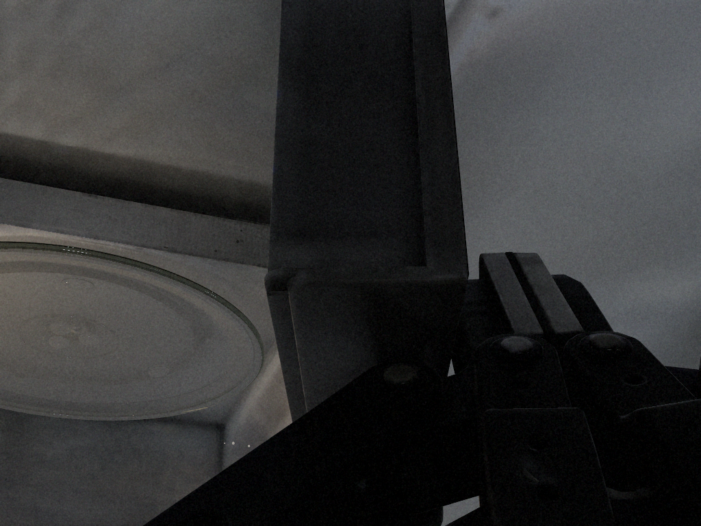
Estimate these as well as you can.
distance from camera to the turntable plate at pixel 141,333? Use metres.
It's about 0.565 metres away.
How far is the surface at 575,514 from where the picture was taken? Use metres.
Maybe 0.084 metres.
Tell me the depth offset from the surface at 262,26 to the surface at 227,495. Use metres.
Approximately -0.307 metres.
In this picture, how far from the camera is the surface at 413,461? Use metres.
Depth: 0.118 metres.
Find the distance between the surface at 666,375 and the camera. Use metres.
Estimated at 0.116 metres.
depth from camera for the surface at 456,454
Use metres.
0.120 metres from the camera.
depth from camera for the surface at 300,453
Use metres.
About 0.105 metres from the camera.
